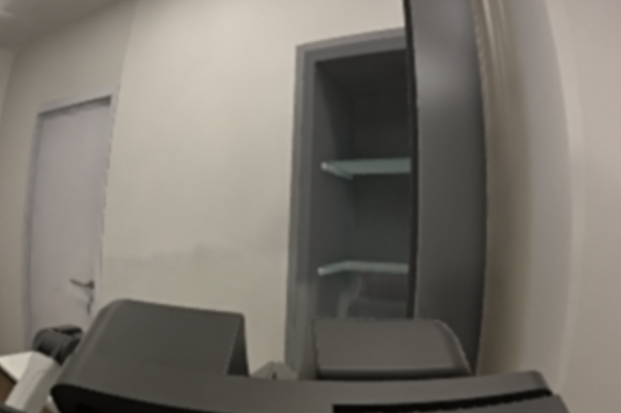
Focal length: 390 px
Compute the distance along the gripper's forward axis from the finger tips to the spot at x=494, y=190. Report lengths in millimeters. 25 mm.
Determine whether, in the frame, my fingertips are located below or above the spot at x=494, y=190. Below.
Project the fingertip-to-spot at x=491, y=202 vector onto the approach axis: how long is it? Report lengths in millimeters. 24 mm.
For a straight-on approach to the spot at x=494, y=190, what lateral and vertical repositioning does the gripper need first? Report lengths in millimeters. Right by 87 mm, up by 70 mm.
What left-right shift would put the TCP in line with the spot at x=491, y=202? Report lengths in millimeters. Right by 86 mm.
